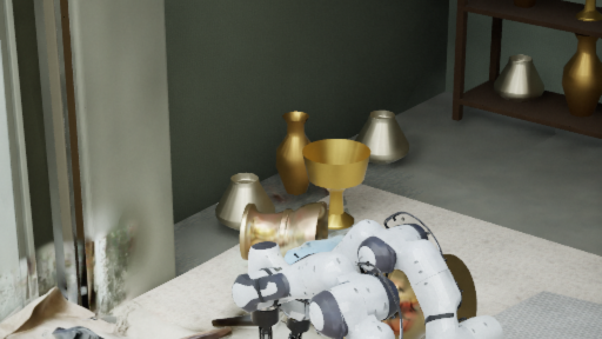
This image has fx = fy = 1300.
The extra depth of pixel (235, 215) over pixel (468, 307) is one hundred centimetres.
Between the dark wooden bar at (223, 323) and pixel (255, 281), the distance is one hundred forty-one centimetres.
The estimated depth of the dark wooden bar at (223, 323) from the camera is four hundred sixty centimetres.
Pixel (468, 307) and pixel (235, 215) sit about one hundred thirty-one centimetres from each other.
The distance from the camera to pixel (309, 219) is four hundred sixty-eight centimetres.
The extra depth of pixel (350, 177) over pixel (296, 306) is one hundred seventy-seven centimetres.
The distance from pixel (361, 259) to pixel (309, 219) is one hundred eighteen centimetres.
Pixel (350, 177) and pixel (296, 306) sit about one hundred eighty-one centimetres from each other.
